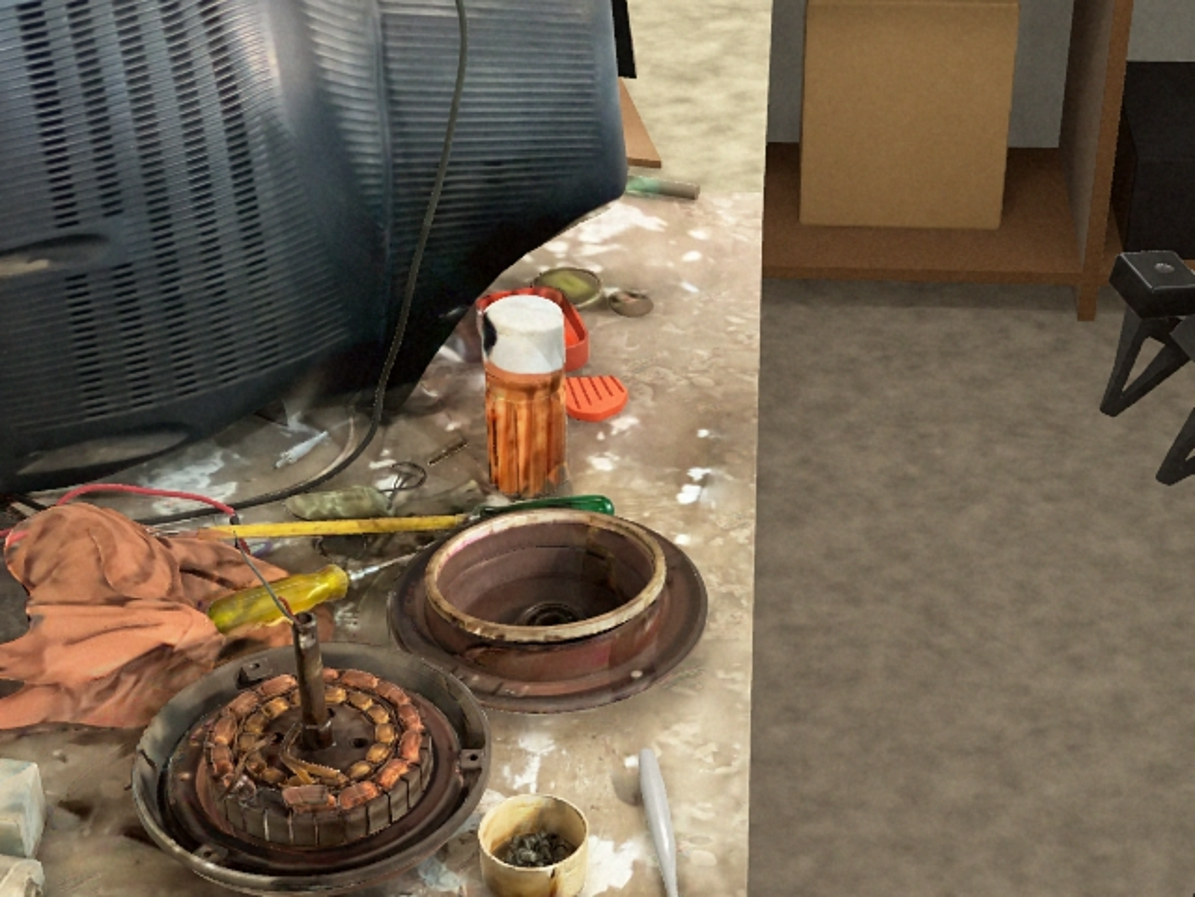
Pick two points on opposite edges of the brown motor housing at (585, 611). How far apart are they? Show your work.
Physical size ~ 19.7 cm
Opposite edges: (386, 611), (707, 611)
Size in the image = 707 - 386 = 321 px
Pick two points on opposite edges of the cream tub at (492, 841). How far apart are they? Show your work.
Physical size ~ 5.9 cm
Opposite edges: (478, 845), (588, 845)
Size in the image = 588 - 478 = 110 px
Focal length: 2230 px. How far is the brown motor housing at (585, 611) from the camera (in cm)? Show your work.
Distance from the camera = focal length * physical size / size in the image = 2230 * 19.7 / 321 = 136.9 cm
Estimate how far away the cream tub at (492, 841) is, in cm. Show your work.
Distance from the camera = focal length * physical size / size in the image = 2230 * 5.9 / 110 = 119.6 cm
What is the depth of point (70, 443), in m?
1.470
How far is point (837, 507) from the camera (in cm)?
283.7
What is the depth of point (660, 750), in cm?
131.2
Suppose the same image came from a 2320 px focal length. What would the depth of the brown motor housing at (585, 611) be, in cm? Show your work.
Distance from the camera = focal length * physical size / size in the image = 2320 * 19.7 / 321 = 142.4 cm
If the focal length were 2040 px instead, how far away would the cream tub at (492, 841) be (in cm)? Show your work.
Distance from the camera = focal length * physical size / size in the image = 2040 * 5.9 / 110 = 109.4 cm
